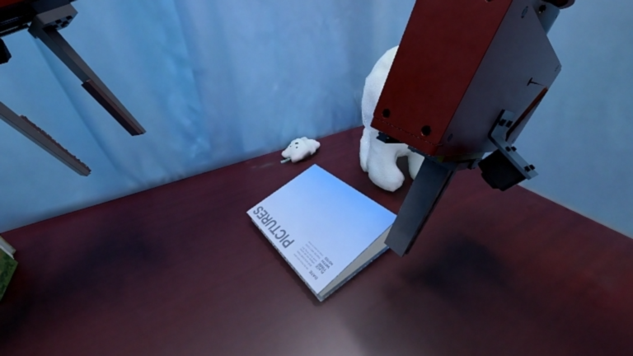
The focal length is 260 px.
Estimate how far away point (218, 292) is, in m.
0.277
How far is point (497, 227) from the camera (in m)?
0.331
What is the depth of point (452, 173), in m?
0.201
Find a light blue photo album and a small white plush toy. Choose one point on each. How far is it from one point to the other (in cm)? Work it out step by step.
Light blue photo album: at (307, 221), depth ≈ 31.5 cm
Small white plush toy: at (296, 146), depth ≈ 48.6 cm
Offset across the image ≈ 11.6 cm
Depth offset = 48.6 - 31.5 = 17.1 cm
Distance = sqrt(offset across the image^2 + depth offset^2) = sqrt(11.6^2 + 17.1^2) = 20.7 cm
